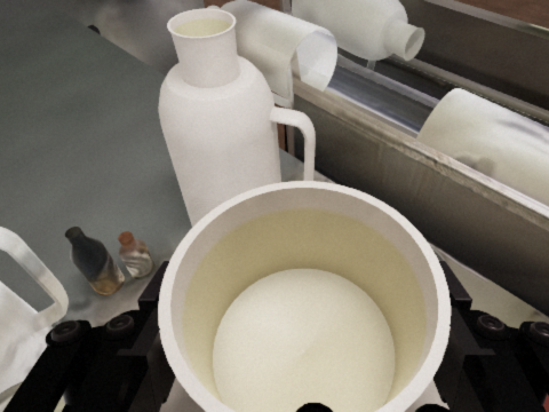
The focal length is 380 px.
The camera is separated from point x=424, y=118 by 829 mm.
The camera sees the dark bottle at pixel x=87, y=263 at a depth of 439 mm.
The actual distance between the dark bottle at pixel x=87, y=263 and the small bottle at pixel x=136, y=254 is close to 53 mm.
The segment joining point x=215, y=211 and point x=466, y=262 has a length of 520 mm.
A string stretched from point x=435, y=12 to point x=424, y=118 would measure 232 mm.
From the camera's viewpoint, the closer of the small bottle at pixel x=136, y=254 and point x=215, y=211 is point x=215, y=211.
